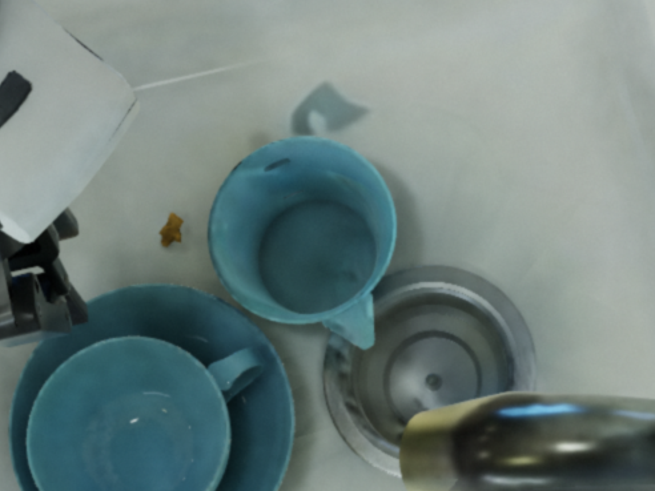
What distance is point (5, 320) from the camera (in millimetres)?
762

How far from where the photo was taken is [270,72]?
3.600ft

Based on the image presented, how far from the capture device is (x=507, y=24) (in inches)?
42.83

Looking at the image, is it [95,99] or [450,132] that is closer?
[95,99]

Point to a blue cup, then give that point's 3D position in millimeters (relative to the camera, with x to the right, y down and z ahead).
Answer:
(107, 463), at (-114, 113, 1048)

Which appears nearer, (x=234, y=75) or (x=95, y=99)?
(x=95, y=99)

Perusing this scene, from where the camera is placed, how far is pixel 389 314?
1079 mm

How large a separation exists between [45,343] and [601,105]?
317 millimetres

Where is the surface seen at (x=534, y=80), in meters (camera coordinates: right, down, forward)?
(0.111, -0.089, 1.080)

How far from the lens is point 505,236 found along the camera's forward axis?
1.066 m

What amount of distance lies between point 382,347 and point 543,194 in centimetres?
12.0

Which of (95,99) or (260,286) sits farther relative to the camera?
(260,286)

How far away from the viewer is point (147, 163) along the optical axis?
3.587ft

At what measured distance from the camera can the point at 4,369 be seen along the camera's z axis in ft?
3.526

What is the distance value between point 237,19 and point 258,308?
175 mm

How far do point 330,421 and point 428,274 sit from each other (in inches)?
3.64

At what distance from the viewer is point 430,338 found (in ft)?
3.593

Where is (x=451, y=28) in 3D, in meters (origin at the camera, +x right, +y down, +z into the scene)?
(0.067, -0.117, 1.091)
